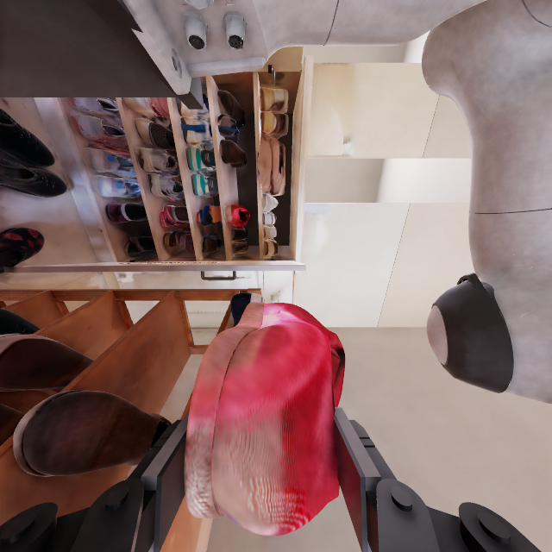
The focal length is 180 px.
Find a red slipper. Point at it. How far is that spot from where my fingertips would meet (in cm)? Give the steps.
Where the fingertips would meet: at (266, 427), depth ≈ 9.1 cm
Red slipper: at (278, 423), depth ≈ 7.2 cm
Forward = object depth - fingertip depth = 7.2 - 9.1 = -1.9 cm
Right of the fingertips ≈ 0.6 cm
Down from the fingertips ≈ -1.8 cm
Total distance = sqrt(forward^2 + right^2 + down^2) = sqrt((-1.9)^2 + 0.6^2 + (-1.8)^2) = 2.7 cm
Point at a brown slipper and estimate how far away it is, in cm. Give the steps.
Location: (80, 441)
Edges: (86, 389), (96, 470)
Span in the image = sqrt((96 - 86)^2 + (470 - 389)^2) = 82 px
Physical span ≈ 10.4 cm
Distance = focal length * physical span / span in the image = 180 * 10.4 / 82 = 22.8 cm
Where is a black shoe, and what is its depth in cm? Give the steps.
Location: (12, 145)
Edges: (11, 156), (30, 132)
Span in the image = sqrt((30 - 11)^2 + (156 - 132)^2) = 31 px
Physical span ≈ 10.1 cm
Distance = focal length * physical span / span in the image = 180 * 10.1 / 31 = 58.6 cm
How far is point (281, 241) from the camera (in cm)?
119.5
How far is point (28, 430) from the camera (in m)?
0.199
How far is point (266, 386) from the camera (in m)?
0.078
